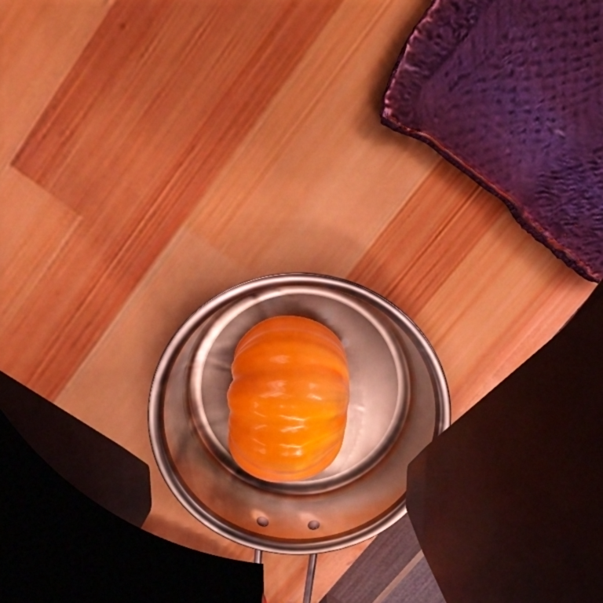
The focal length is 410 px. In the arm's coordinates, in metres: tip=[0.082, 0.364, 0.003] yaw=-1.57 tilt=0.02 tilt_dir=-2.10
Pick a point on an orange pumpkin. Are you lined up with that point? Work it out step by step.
Orange pumpkin: at (300, 430)
Spot straight below the gripper: (282, 427)
Error right in the image: about 0.005 m
Error up in the image: about -0.001 m
Image right, in the arm's axes = (cos(yaw), sin(yaw)) = (cos(-1.57), sin(-1.57)) = (0.001, -1.000)
Image up, in the arm's axes = (-sin(yaw), cos(yaw)) = (1.000, 0.001)
Move = error right * image right + error up * image up = 0.005 * (0.001, -1.000) + (-0.001) * (1.000, 0.001) = (-0.001, -0.005) m
New position = tip + move = (0.082, 0.364) + (-0.001, -0.005) = (0.081, 0.359) m
Length of the move = sqrt((-0.001)^2 + (-0.005)^2) = 0.005 m
Lined up (within 0.02 m)? 0.005 < 0.02, so yes
